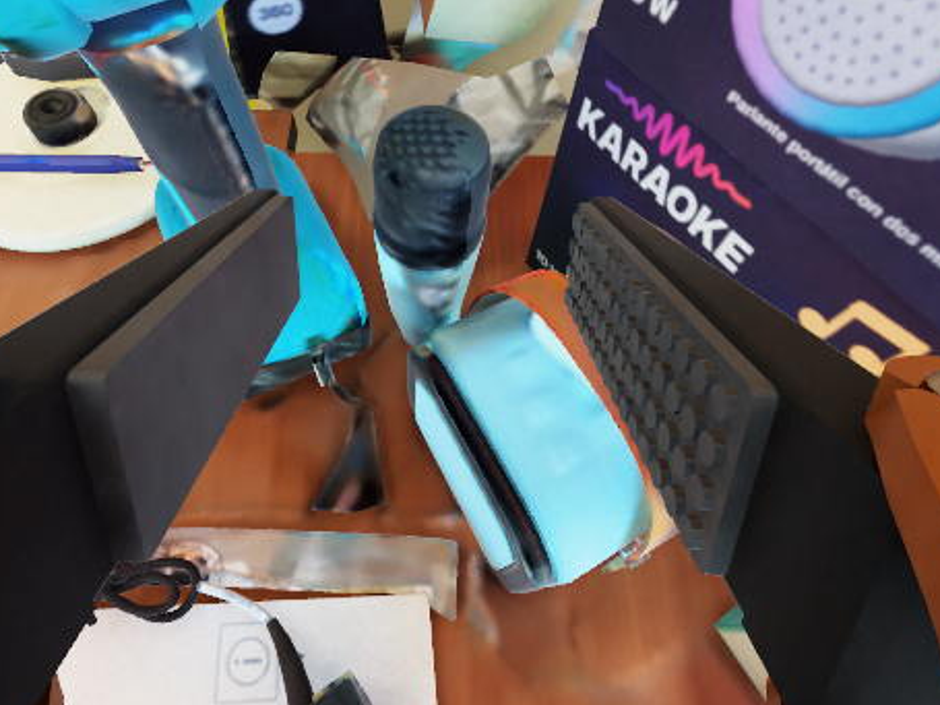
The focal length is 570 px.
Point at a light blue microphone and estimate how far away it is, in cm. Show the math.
Position in the image: (418, 271)
Edges: (373, 226), (484, 226)
Size in the image = 484 − 373 = 111 px
True size ≈ 3.7 cm
Depth = focal length × true size / size in the image = 570 × 3.7 / 111 = 19.0 cm
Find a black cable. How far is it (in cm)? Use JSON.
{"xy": [279, 635], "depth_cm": 19.6}
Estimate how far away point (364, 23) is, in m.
0.407
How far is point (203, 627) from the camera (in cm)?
20.9
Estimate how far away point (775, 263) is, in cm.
16.0
